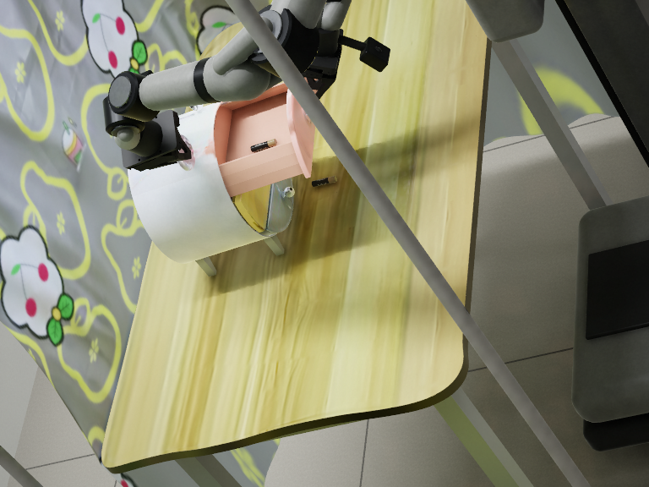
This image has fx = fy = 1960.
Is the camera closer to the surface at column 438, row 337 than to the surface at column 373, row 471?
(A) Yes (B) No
(A) Yes
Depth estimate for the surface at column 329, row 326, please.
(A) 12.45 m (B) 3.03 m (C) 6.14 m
(B) 3.03 m
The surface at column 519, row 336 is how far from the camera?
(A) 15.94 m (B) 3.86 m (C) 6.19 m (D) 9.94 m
(B) 3.86 m
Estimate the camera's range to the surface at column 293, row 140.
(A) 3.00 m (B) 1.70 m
(A) 3.00 m
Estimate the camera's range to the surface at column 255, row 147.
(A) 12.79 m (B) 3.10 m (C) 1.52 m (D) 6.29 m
(B) 3.10 m
